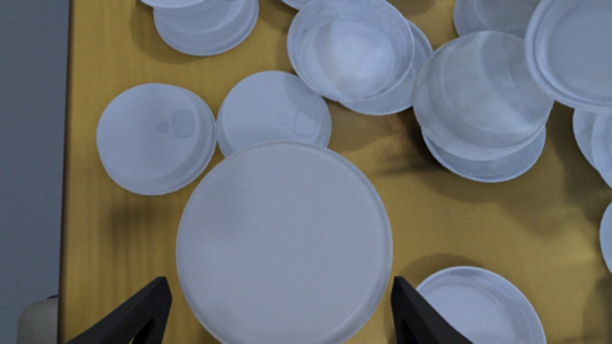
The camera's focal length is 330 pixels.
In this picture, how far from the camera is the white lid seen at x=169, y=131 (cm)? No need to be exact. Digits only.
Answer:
22
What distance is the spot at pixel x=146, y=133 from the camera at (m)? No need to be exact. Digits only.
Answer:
0.22
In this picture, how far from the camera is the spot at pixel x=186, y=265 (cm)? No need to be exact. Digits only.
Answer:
11
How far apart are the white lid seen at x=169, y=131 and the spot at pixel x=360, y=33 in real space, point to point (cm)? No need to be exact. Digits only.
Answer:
15
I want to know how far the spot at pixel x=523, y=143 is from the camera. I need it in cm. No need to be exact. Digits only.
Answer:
20
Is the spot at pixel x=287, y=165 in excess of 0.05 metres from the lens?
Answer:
Yes.
